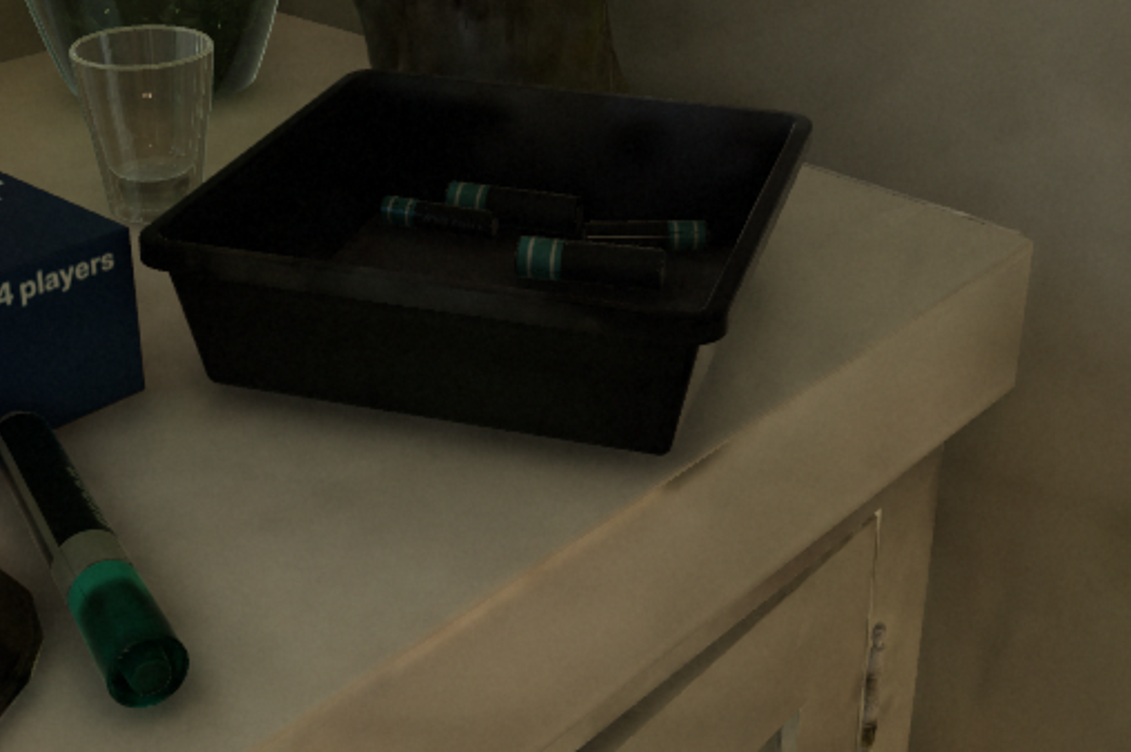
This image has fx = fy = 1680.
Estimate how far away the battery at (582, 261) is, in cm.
55.3
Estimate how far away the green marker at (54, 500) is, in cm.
41.4
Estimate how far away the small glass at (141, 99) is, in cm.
63.8
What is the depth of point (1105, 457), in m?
0.62
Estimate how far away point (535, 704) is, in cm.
44.0
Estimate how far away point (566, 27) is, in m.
0.63
